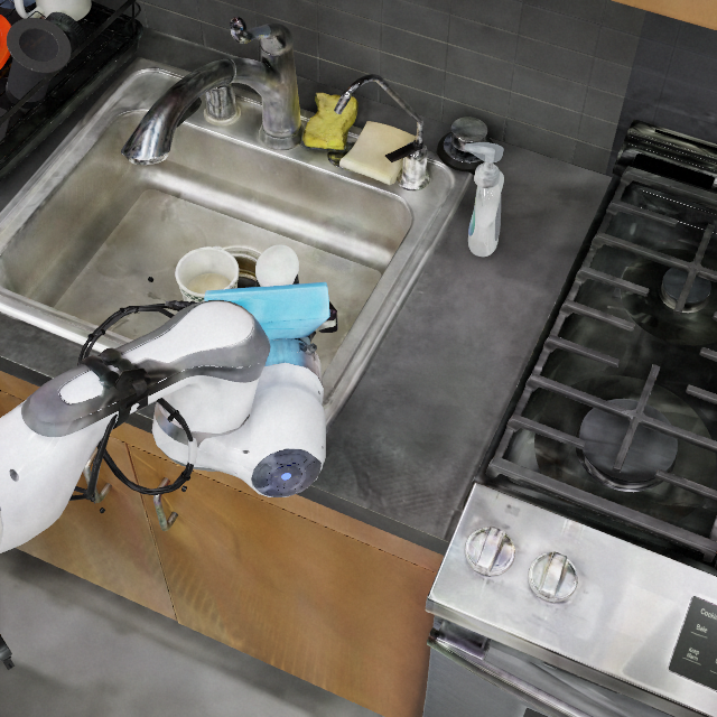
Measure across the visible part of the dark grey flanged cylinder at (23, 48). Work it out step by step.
Real span ~ 7.3 cm
Edge pixels: (9, 29), (44, 76)
Span in pixels = sqrt((44 - 9)**2 + (76 - 29)**2) = 59 px
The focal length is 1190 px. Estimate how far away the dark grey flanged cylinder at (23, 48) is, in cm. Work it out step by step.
Depth = focal length * real span / span in pixels = 1190 * 7.3 / 59 = 147.2 cm
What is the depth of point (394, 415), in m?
1.429
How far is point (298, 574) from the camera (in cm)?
166.2
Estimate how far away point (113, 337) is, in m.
1.488
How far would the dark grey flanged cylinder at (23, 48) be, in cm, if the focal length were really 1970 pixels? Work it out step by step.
Depth = focal length * real span / span in pixels = 1970 * 7.3 / 59 = 243.7 cm
